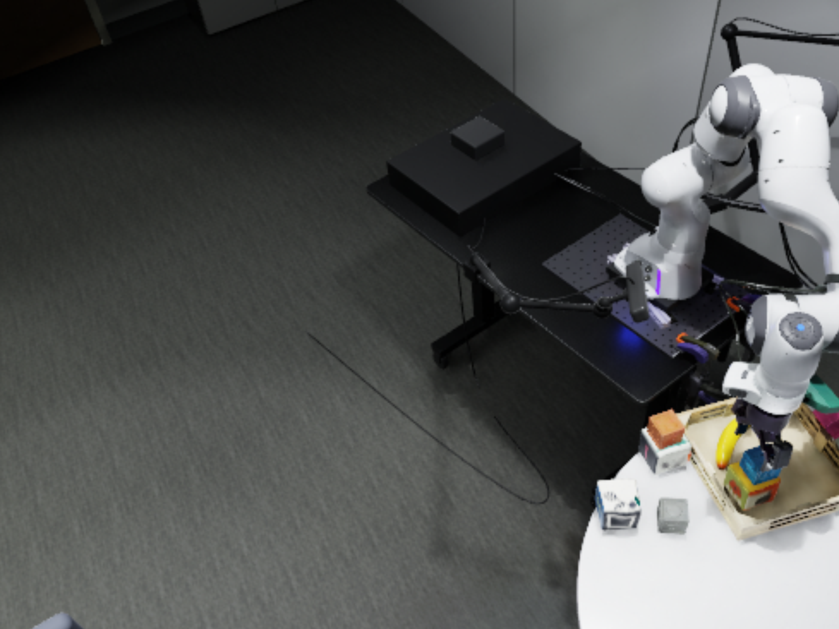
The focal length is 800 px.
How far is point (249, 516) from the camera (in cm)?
268.2
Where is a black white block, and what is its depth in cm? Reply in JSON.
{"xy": [647, 446], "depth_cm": 173.9}
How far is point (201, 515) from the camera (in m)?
2.710
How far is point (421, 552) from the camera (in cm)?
252.3
